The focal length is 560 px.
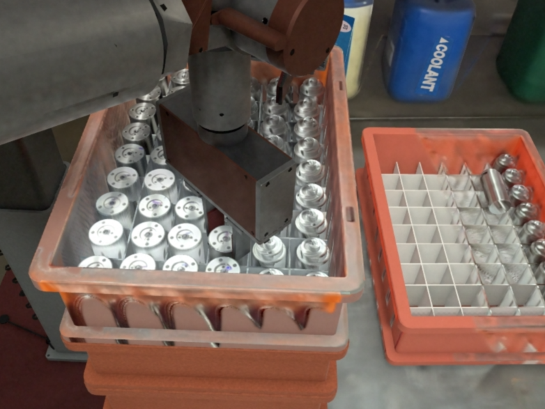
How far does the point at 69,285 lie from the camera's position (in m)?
0.548

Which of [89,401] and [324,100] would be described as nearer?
[324,100]

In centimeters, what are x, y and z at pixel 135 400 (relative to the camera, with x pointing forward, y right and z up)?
(78.6, -19.2, -27.4)

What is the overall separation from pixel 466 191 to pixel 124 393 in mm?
717

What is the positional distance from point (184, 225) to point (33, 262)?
0.164m

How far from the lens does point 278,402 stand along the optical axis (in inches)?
30.69

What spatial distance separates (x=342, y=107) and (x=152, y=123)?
0.862 ft

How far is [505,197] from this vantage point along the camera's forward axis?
1.014m

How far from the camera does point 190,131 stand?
0.519m

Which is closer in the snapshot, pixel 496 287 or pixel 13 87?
pixel 13 87

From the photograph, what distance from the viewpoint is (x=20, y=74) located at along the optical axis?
246 mm

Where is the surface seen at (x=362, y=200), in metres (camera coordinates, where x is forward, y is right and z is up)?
(1.113, 0.180, 0.008)

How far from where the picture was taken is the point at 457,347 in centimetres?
87.8

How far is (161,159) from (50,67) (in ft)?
1.517

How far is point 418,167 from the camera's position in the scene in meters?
1.128

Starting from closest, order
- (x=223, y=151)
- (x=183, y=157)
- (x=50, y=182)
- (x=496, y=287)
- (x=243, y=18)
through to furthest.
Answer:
1. (x=243, y=18)
2. (x=223, y=151)
3. (x=183, y=157)
4. (x=496, y=287)
5. (x=50, y=182)

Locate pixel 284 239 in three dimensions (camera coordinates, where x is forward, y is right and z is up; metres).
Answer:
(0.666, 0.014, -0.041)

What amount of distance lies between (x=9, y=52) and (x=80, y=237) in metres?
0.425

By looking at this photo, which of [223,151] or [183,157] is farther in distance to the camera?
[183,157]

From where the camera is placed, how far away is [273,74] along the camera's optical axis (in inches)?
33.93

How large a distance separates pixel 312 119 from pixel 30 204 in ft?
1.923

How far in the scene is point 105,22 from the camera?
0.900ft

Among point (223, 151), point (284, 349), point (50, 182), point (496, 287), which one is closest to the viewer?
point (223, 151)
